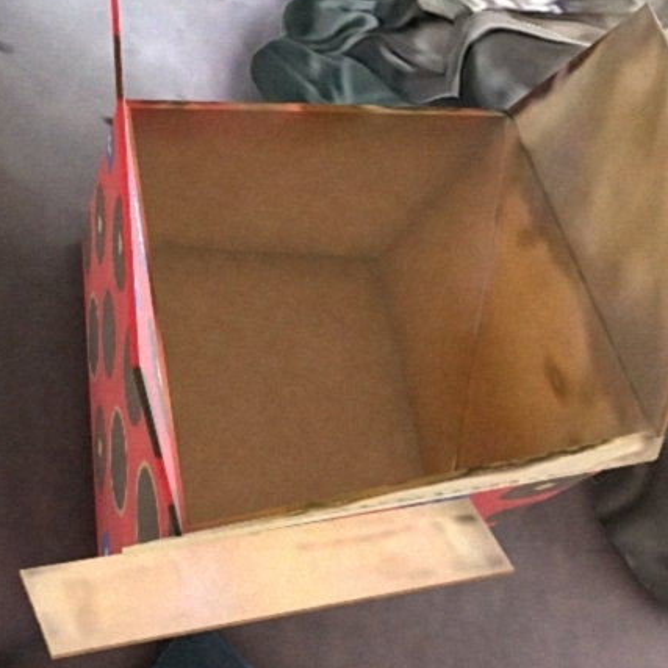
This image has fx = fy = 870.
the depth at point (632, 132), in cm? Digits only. 26.1
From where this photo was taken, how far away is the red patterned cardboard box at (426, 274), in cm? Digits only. 35.1
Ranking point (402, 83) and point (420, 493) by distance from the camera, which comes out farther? point (402, 83)
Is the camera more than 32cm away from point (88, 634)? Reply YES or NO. NO
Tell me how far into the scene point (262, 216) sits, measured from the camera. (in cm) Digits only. 33.9
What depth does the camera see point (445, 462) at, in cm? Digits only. 34.0
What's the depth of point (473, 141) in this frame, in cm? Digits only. 31.0
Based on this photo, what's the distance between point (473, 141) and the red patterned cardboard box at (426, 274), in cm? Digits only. 6.2
